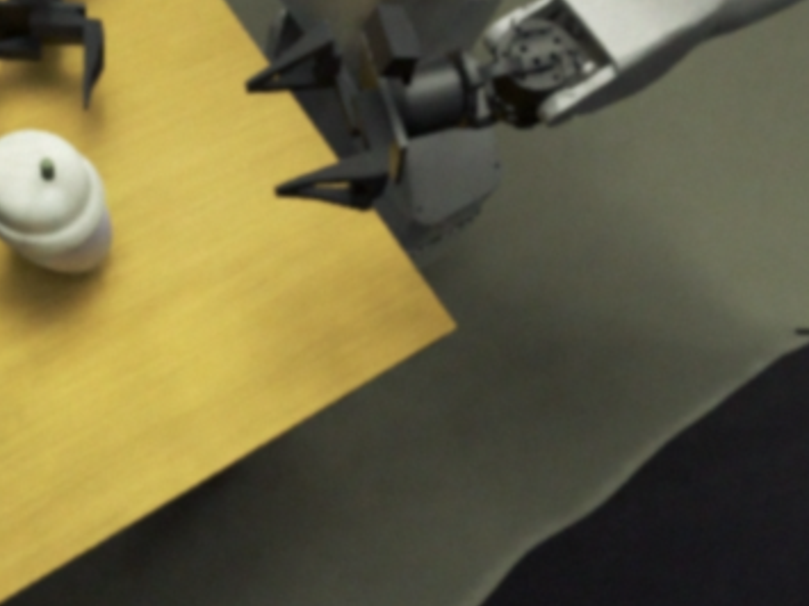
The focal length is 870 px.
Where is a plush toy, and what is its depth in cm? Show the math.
Location: (64, 197)
Endpoints: (6, 243), (88, 161)
Size in the image = √((88 − 6)² + (243 − 161)²) = 116 px
True size ≈ 10.6 cm
Distance from the camera = focal length × true size ÷ size in the image = 870 × 10.6 ÷ 116 = 79.5 cm
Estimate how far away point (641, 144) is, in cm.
212.6
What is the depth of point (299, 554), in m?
1.606
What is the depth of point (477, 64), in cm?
65.5
